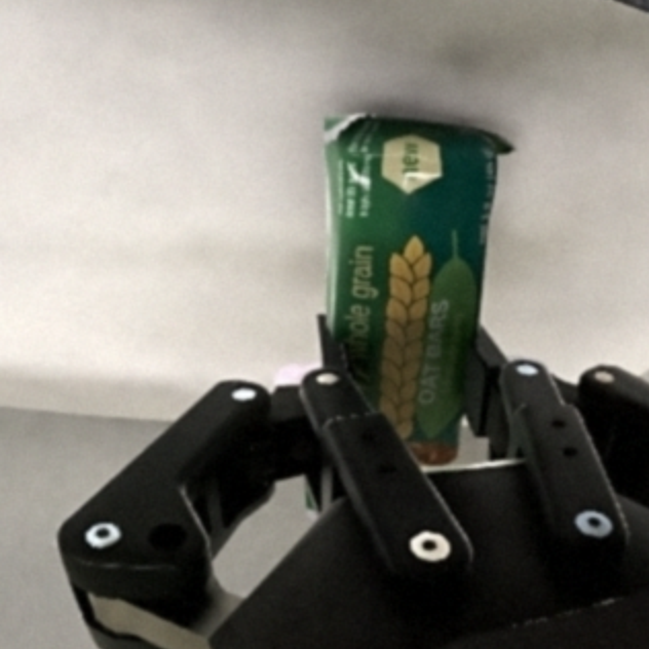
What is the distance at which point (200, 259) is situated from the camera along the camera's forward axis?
202 mm

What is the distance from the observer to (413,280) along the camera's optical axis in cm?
14.2

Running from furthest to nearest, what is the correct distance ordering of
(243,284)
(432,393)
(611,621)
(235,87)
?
(243,284), (432,393), (235,87), (611,621)

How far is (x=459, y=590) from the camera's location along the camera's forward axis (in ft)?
0.242

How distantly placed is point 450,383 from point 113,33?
0.402 ft

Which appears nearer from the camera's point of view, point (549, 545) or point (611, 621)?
point (611, 621)

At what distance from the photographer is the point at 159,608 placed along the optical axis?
0.079m

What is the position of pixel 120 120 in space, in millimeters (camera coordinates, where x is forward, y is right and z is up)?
(139, -53, 53)

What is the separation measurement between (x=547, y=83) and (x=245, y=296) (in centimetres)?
13.9

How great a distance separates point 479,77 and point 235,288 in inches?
4.91

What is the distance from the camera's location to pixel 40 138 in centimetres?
14.2

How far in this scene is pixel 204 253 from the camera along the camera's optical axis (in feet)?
0.653

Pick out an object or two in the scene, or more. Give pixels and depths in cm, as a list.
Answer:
- green packet (420, 247): 13.8 cm

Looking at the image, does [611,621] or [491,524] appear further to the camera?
[491,524]

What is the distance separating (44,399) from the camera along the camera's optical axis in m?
0.338

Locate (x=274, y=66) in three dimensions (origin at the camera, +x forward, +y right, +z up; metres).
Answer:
(0.128, -0.011, 0.060)

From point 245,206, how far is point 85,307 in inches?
3.83

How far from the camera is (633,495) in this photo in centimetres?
11.8
